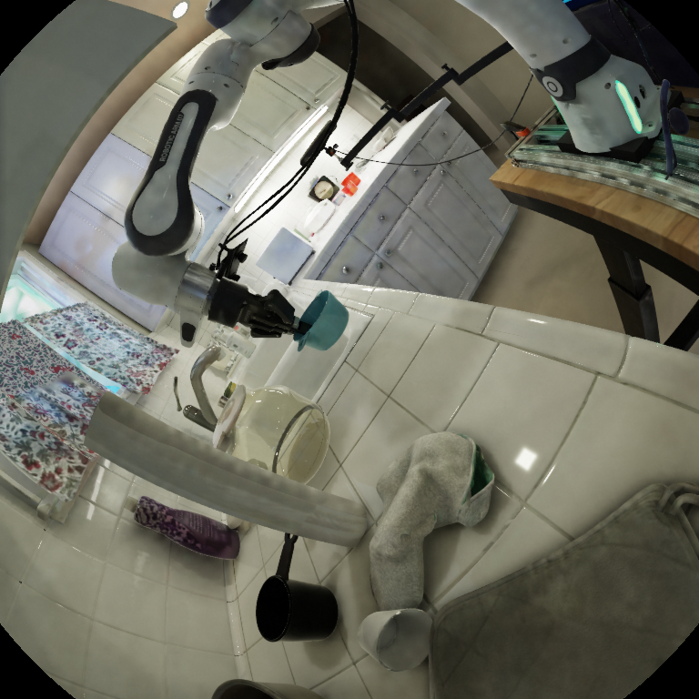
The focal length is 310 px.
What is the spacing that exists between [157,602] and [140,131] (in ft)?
6.296

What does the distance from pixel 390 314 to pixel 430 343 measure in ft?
0.441

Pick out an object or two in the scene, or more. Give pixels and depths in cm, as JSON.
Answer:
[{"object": "light grey rag", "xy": [414, 488], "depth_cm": 22.3}, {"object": "white tube", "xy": [113, 435], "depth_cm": 18.1}, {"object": "purple soap bottle", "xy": [210, 530], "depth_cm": 46.1}, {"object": "teal round container", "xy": [321, 315], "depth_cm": 44.2}, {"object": "black measuring cup", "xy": [316, 612], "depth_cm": 22.0}, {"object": "base cabinet door", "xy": [472, 234], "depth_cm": 154.7}]

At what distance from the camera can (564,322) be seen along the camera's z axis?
8.73 inches

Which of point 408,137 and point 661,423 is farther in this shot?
point 408,137

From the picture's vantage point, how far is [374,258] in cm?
138.4

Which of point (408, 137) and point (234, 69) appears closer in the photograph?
point (234, 69)

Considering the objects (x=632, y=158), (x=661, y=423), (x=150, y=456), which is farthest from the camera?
(x=632, y=158)

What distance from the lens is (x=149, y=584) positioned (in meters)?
0.313

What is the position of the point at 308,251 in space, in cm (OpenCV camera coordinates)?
(-18.6, -45.0, 135.2)

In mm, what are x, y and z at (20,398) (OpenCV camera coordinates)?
(-678, 100, 360)

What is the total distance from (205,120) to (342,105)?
7.42 inches

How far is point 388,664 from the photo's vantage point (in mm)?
137

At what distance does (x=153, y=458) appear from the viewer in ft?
0.640

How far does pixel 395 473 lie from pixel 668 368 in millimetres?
247

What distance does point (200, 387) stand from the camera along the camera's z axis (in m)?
0.812

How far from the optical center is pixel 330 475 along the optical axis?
38.8cm

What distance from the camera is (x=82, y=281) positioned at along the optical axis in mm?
1153
